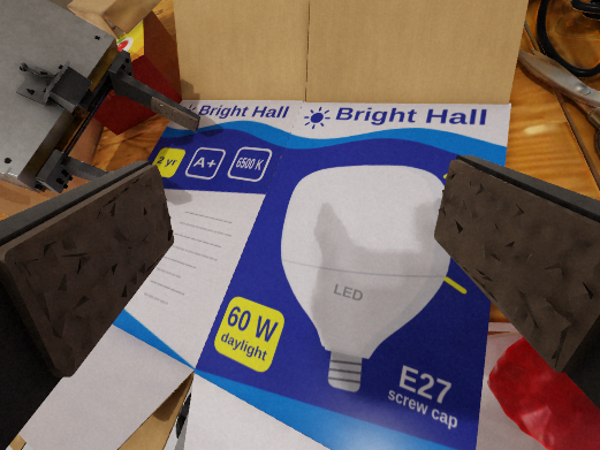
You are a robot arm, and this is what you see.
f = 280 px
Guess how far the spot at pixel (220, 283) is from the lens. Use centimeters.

23.7 centimeters.

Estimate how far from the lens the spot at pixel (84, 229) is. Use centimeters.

About 4.9 centimeters.

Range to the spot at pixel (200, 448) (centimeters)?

About 18.1 centimeters from the camera.

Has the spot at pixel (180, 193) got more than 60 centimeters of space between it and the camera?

no

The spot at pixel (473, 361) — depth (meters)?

The camera is 0.167 meters from the spot at pixel (473, 361).

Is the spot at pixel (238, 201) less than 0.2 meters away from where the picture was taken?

no

